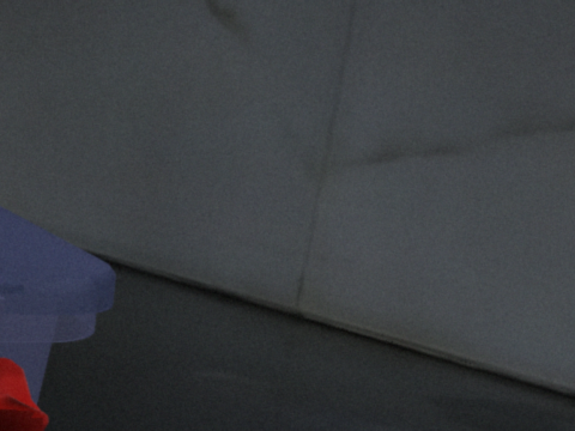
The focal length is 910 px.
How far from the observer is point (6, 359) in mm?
223

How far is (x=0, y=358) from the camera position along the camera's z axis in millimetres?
223

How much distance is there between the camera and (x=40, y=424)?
0.658 feet

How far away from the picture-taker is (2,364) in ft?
0.724

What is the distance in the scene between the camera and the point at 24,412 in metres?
0.197

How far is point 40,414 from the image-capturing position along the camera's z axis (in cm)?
20.1

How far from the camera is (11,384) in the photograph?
0.707ft

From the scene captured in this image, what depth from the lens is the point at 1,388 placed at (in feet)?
0.699

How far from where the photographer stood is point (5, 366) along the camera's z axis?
0.220 meters
